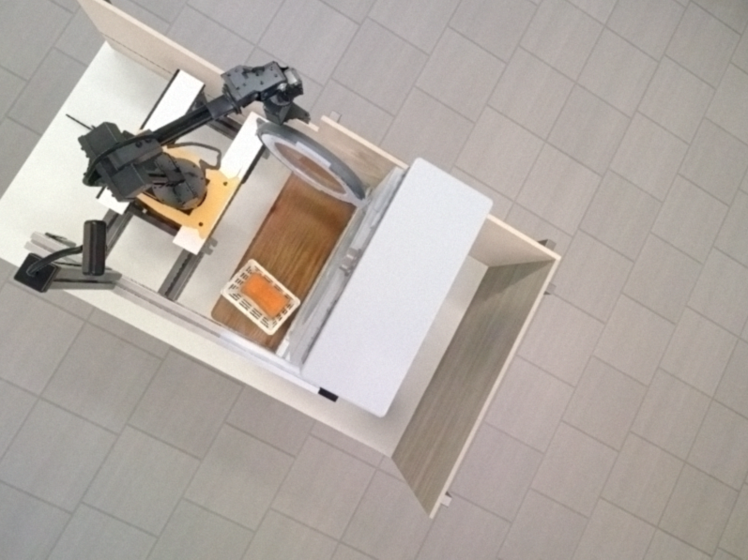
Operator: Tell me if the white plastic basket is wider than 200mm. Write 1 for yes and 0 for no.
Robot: 0
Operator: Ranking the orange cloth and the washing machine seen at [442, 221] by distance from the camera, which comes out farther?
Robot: The orange cloth.
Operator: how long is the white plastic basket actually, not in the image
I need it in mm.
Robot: 148mm.
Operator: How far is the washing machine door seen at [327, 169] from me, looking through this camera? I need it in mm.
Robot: 985mm.
